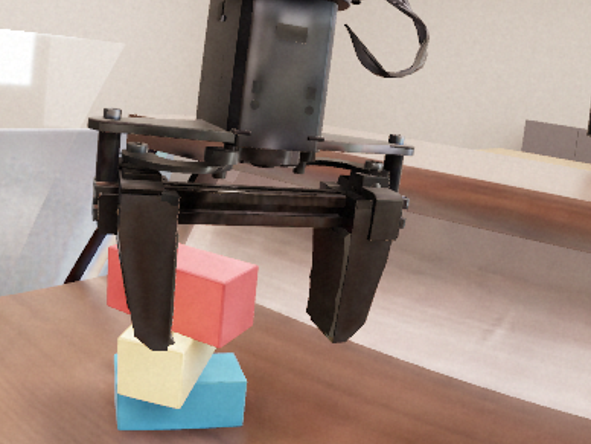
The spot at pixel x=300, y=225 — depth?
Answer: 164 mm
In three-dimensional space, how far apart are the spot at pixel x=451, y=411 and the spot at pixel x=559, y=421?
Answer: 64 mm
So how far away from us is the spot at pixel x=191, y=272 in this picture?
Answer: 212 mm
